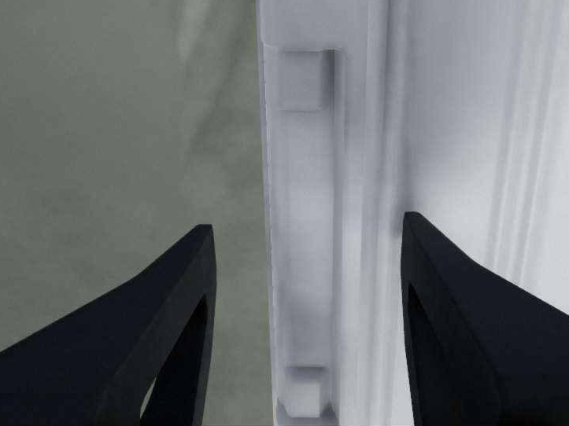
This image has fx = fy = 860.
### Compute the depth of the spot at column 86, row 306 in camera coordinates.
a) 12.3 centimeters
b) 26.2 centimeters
a) 12.3 centimeters

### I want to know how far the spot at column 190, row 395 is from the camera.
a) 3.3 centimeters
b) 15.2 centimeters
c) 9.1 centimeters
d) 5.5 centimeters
b) 15.2 centimeters

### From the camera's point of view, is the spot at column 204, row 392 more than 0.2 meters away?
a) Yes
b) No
b) No

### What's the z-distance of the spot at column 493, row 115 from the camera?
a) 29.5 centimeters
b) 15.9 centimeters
b) 15.9 centimeters

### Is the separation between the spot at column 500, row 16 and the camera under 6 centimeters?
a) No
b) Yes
a) No

